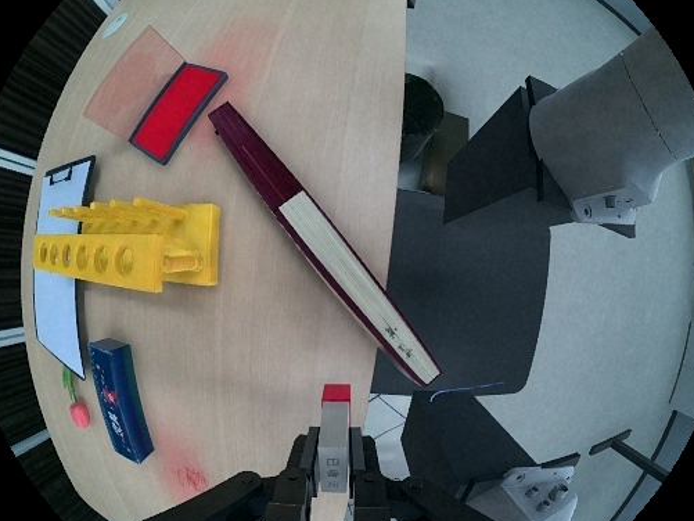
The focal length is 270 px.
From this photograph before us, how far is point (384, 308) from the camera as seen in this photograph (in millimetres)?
200

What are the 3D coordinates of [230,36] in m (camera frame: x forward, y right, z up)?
(0.234, -0.151, 0.289)

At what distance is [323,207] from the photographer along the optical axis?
22.8cm

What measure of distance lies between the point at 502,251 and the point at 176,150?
851 mm

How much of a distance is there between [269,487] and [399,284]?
2.270ft

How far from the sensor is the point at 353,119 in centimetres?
22.9

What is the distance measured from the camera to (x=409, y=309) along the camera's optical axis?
2.440 feet

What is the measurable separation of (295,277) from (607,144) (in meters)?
0.310

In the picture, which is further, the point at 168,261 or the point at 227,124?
the point at 227,124

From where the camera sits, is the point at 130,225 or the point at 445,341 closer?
the point at 130,225

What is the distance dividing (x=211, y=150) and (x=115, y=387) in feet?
0.923

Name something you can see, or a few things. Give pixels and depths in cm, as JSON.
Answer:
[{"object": "pink tulip", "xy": [69, 377], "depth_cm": 21.8}, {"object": "clipboard", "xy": [64, 305], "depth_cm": 21.5}, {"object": "yellow test tube rack", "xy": [136, 247], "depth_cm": 14.0}, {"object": "dark blue box", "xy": [133, 445], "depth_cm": 19.1}, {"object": "dark red folding fan", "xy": [298, 211], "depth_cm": 20.7}]

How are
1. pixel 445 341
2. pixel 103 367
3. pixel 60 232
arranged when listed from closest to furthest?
1. pixel 103 367
2. pixel 60 232
3. pixel 445 341

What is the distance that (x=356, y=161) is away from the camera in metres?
0.229

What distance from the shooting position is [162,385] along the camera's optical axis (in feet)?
0.751

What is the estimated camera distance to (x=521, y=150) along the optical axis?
0.242m

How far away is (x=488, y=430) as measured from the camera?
0.351m

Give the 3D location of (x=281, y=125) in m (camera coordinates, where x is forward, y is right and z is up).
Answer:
(0.230, -0.063, 0.131)
